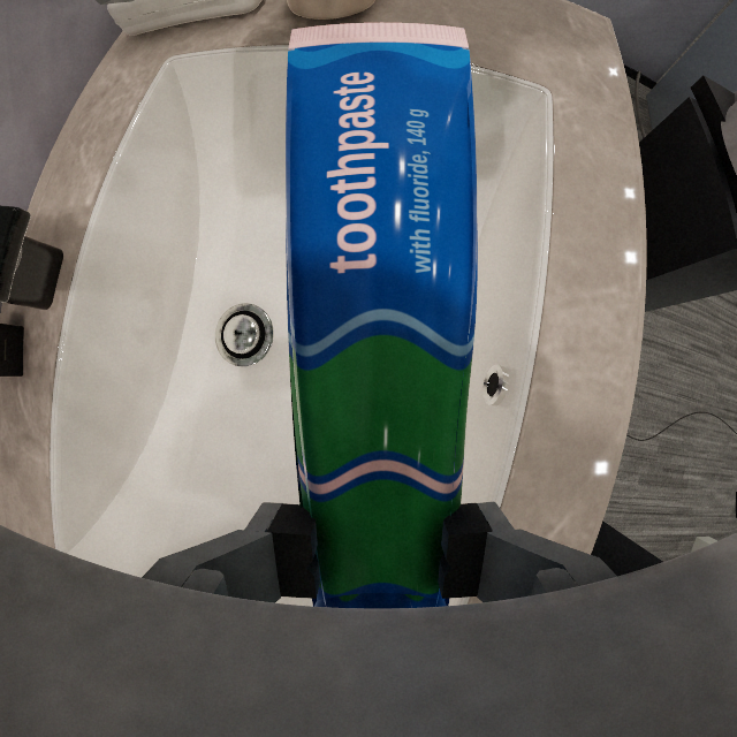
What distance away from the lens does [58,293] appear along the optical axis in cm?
20.4

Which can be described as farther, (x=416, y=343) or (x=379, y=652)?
(x=416, y=343)

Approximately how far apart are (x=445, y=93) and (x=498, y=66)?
0.203 meters

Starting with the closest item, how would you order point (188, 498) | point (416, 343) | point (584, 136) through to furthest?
1. point (416, 343)
2. point (584, 136)
3. point (188, 498)

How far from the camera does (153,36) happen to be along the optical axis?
8.11 inches

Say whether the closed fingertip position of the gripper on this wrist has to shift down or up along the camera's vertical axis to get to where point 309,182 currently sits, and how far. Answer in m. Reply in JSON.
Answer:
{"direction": "up", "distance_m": 0.084}

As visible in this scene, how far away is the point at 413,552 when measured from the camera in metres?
0.073

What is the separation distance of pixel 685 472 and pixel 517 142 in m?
1.370

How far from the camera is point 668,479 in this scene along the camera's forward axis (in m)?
0.952

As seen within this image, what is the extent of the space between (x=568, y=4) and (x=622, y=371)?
359 millimetres

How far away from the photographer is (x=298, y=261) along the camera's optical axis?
0.078m

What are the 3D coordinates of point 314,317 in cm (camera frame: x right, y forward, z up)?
(-1.1, 7.6, 1.1)

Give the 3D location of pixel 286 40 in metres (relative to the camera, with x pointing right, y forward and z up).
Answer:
(-0.064, 0.200, 0.253)

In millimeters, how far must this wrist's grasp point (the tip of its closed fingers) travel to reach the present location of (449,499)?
23

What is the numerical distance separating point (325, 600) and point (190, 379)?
1.038ft

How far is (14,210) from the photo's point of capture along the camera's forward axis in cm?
10.2

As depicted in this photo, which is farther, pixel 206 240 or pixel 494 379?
pixel 206 240

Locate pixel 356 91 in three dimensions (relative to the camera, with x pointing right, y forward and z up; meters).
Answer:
(-0.003, 0.077, 0.072)

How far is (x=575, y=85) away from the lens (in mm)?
193

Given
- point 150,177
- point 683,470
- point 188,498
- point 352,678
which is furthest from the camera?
point 683,470

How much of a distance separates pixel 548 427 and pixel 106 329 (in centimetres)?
32.5

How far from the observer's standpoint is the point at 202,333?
34.5 cm

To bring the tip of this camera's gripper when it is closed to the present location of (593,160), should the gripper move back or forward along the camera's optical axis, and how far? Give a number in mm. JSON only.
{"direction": "forward", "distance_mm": 104}

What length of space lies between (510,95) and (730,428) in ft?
5.173

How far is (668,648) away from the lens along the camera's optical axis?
0.068 ft

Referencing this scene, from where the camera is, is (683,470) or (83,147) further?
(683,470)

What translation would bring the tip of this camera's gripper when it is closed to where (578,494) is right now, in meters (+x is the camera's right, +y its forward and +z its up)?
(0.125, 0.102, -0.036)
